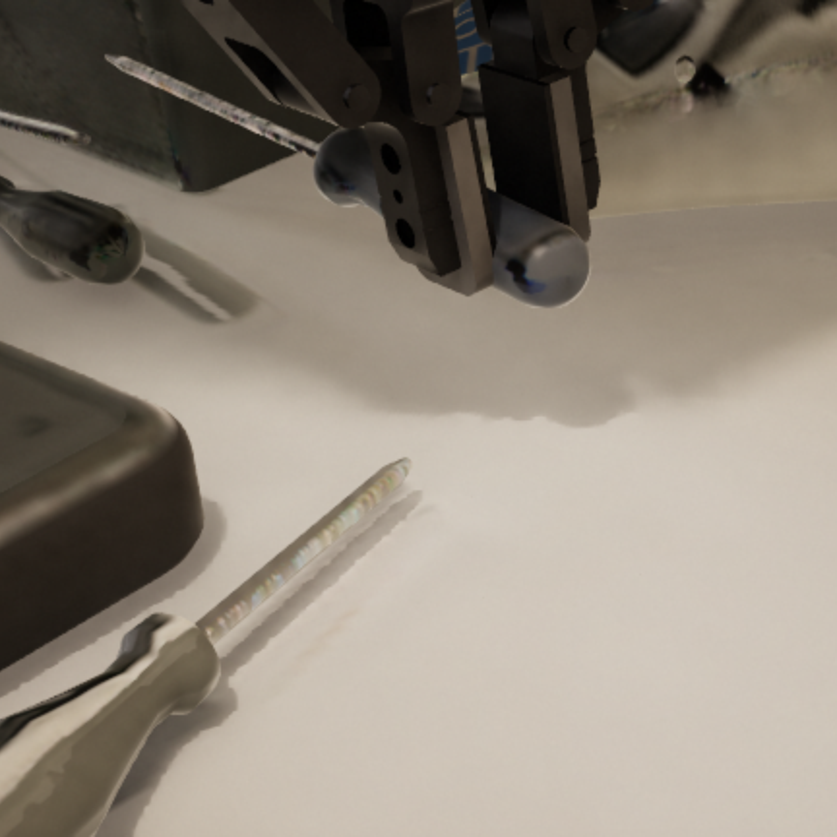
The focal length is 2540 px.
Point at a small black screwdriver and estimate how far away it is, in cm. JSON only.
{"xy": [74, 239], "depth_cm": 60.6}
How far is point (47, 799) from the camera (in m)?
0.40
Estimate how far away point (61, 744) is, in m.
0.41
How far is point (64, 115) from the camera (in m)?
0.69
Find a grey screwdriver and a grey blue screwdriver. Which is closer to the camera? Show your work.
Grey screwdriver: pixel (93, 746), depth ~ 41.6 cm
Grey blue screwdriver: pixel (553, 254), depth ~ 49.5 cm
Compare the depths: 41.6 < 49.5
Closer to the camera: grey screwdriver
